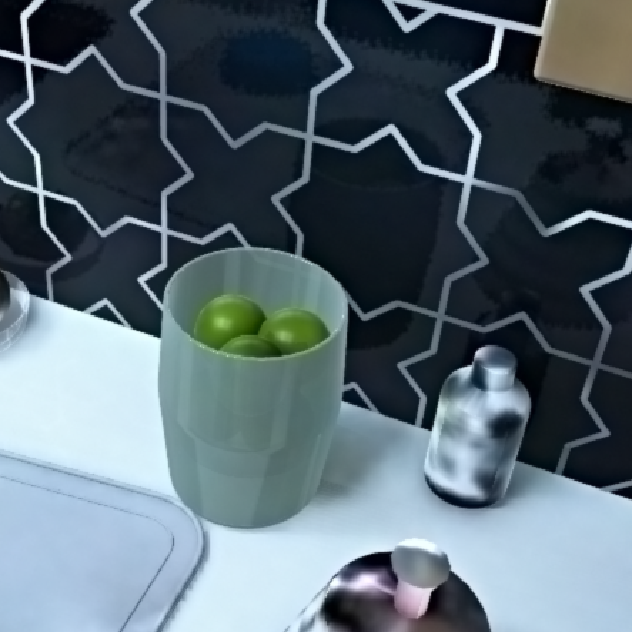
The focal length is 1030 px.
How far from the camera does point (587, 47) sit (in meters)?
0.240

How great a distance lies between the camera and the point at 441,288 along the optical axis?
0.700 metres

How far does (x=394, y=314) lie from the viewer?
2.386 ft

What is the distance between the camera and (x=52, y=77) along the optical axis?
0.727 metres

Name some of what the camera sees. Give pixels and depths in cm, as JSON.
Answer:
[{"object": "small bottle", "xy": [471, 418], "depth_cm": 66.7}]

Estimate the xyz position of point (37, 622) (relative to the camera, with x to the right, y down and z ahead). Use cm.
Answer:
(-16.7, 18.4, 61.0)

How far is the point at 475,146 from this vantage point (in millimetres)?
632

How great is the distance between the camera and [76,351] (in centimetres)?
81.0

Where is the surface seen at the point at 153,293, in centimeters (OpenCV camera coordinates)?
(-12.7, -1.8, 80.6)

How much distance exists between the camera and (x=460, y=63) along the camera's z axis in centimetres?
60.8

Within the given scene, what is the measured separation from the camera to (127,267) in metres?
0.802
